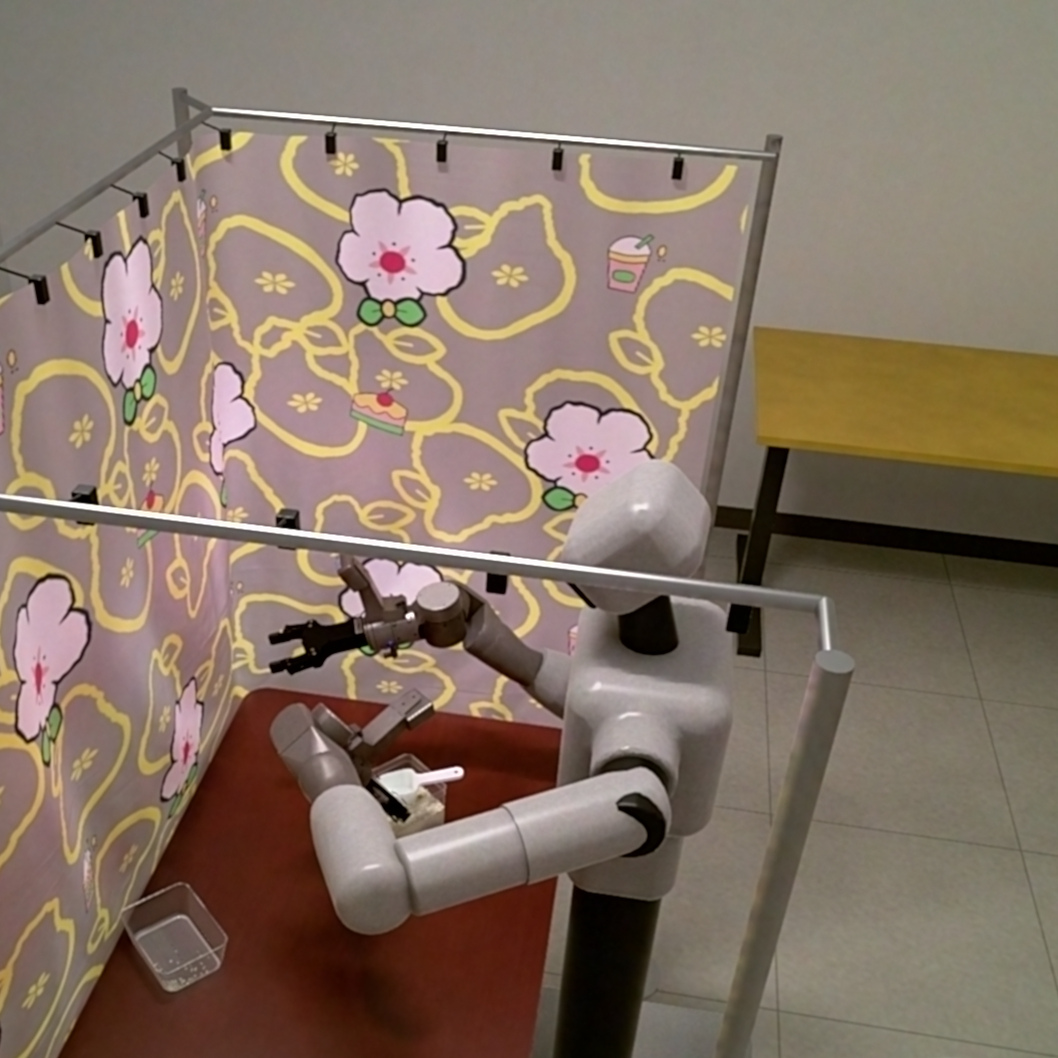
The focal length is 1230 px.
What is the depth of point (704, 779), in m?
1.47
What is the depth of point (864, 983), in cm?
264.6
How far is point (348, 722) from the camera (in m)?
2.15
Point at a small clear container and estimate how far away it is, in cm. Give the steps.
Position in the image: (169, 920)
Edges: (142, 957), (209, 913)
Size in pixels = sqrt((209 - 142)**2 + (957 - 913)**2) = 80 px
Physical size ~ 10.6 cm
Distance from the camera = focal length * physical size / size in pixels = 1230 * 10.6 / 80 = 163.0 cm
